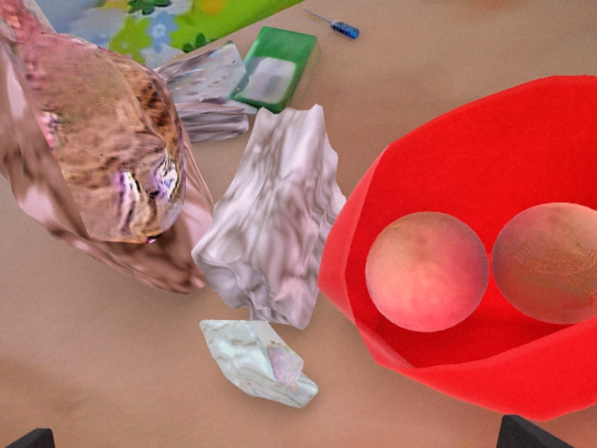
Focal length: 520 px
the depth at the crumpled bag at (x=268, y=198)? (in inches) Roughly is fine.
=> Its depth is about 12 inches.
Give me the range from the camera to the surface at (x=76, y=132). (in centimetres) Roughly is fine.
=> It's about 31 centimetres away.
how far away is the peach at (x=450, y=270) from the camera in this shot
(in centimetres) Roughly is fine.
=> Approximately 26 centimetres.
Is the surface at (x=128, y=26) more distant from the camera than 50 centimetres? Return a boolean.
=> True
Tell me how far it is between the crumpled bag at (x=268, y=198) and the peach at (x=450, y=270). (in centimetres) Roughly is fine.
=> Looks like 11 centimetres.
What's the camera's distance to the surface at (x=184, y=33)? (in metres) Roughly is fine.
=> It's roughly 1.05 metres from the lens.
